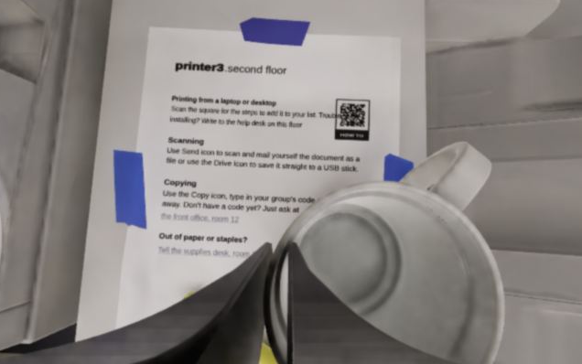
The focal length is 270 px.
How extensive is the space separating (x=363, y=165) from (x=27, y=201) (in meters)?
0.248

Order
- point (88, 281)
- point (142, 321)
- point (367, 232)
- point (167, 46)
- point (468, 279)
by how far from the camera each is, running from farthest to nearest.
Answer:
point (167, 46) → point (88, 281) → point (367, 232) → point (468, 279) → point (142, 321)

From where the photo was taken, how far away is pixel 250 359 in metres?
0.079

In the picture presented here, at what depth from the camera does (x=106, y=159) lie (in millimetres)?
229

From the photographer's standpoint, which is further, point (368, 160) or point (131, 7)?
point (131, 7)

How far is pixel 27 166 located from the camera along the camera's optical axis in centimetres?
19.7

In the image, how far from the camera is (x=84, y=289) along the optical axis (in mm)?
217

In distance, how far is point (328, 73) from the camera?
0.754 ft

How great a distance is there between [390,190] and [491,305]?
56 millimetres

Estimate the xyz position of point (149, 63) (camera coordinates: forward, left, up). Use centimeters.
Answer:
(23.7, 12.0, 10.1)

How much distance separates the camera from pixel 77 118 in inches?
9.24

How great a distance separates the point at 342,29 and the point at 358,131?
9.1 centimetres

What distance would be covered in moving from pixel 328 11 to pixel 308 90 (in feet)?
0.241

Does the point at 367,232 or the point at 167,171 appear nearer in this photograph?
the point at 367,232

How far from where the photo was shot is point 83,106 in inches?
9.49

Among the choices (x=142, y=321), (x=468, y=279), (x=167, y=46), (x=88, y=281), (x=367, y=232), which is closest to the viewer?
(x=142, y=321)

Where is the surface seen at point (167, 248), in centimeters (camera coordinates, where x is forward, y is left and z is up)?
(21.8, 9.8, -5.3)

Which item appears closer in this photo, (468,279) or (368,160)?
(468,279)

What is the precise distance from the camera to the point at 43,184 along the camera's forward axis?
20.9 cm

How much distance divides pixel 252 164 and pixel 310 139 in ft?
0.172

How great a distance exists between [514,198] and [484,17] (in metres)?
0.182

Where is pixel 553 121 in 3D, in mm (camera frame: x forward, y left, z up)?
(251, -254, 59)

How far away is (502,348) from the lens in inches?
9.78
